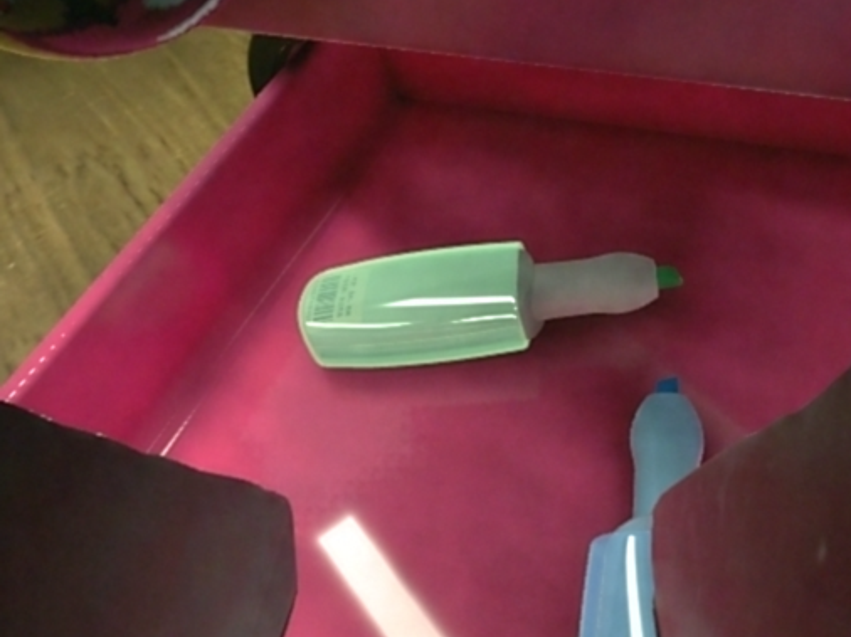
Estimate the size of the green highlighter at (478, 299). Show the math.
Real size ≈ 8.0 cm
Endpoints: (299, 322), (679, 275)
Size in the image = √((679 - 299)² + (322 - 275)²) = 383 px
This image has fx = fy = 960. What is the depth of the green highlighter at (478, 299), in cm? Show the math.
Distance = focal length · real size / size in the image = 960 · 8.0 / 383 = 20.1 cm
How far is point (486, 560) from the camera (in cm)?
17.1
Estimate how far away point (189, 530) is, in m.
0.072
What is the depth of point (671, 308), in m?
0.206
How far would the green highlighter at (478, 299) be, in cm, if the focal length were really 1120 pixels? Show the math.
Distance = focal length · real size / size in the image = 1120 · 8.0 / 383 = 23.4 cm
